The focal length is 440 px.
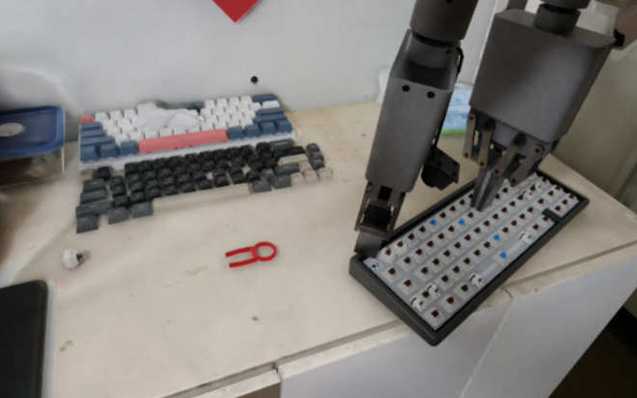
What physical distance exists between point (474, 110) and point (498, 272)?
0.17 metres

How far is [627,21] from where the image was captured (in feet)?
2.67

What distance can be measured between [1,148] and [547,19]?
23.44 inches

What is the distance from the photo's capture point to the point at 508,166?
0.47 meters

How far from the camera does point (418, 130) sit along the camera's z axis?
0.31m

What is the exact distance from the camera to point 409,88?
0.29 metres

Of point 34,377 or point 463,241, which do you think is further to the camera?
point 463,241

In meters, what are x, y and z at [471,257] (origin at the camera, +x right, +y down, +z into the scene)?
(0.164, 0.062, 0.477)

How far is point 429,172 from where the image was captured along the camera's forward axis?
37.5 centimetres

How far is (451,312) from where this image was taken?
42.6cm

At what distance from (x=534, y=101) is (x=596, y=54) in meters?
0.06

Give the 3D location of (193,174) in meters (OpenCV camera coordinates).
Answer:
(-0.164, -0.032, 0.568)

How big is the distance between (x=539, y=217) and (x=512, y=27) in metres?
0.24

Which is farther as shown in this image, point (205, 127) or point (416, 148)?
point (205, 127)

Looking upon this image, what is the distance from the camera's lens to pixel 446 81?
29.9cm

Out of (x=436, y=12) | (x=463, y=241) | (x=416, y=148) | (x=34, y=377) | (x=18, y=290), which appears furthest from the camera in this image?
(x=463, y=241)

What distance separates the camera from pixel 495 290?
1.471 ft

